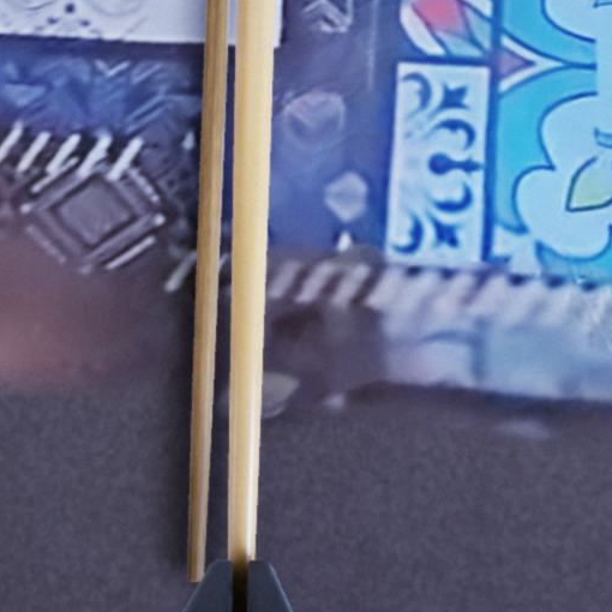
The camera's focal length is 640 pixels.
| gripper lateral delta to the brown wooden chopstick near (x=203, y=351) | left 1.3cm |
